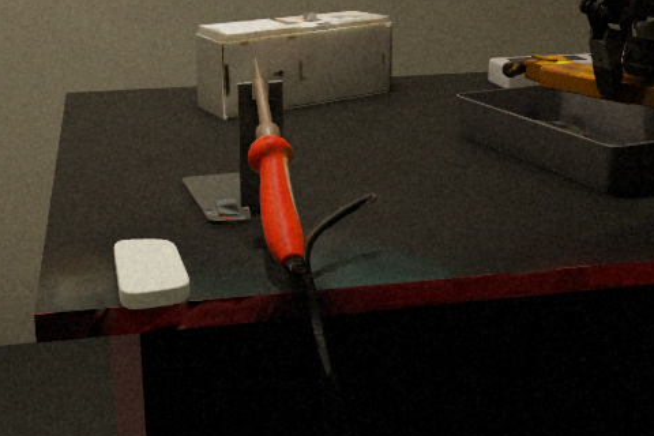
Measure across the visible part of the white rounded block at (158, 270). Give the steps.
True size ≈ 4.0 cm
Edges: (117, 276), (185, 267)
Size in the image = √((185 − 117)² + (276 − 267)²) = 69 px
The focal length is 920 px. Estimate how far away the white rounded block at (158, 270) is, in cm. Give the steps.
Depth = focal length × true size ÷ size in the image = 920 × 4.0 ÷ 69 = 53.3 cm
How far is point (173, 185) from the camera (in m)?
0.736
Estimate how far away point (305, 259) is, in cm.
54.0
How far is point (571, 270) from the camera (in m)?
0.566
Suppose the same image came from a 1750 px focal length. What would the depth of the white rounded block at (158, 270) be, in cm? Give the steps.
Depth = focal length × true size ÷ size in the image = 1750 × 4.0 ÷ 69 = 101.4 cm
